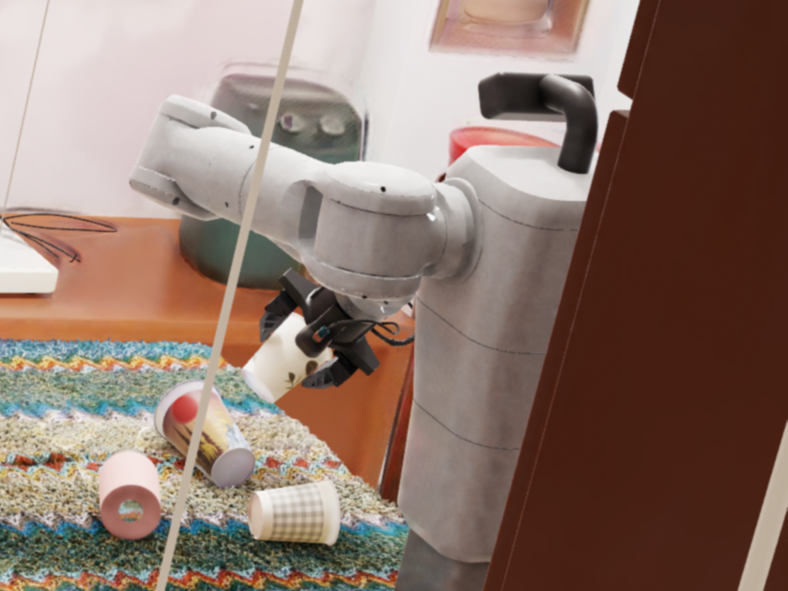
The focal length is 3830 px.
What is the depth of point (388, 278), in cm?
380.5
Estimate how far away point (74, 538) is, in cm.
415.0
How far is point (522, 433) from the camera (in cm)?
392.1
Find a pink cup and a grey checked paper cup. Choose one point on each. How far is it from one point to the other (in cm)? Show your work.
Pink cup: pixel (131, 487), depth ≈ 415.7 cm
Grey checked paper cup: pixel (313, 506), depth ≈ 424.4 cm
Offset across the image ≈ 19.9 cm
Depth offset = 424.4 - 415.7 = 8.7 cm
Total distance = √(offset across the image² + depth offset²) = √(19.9² + 8.7²) = 21.7 cm
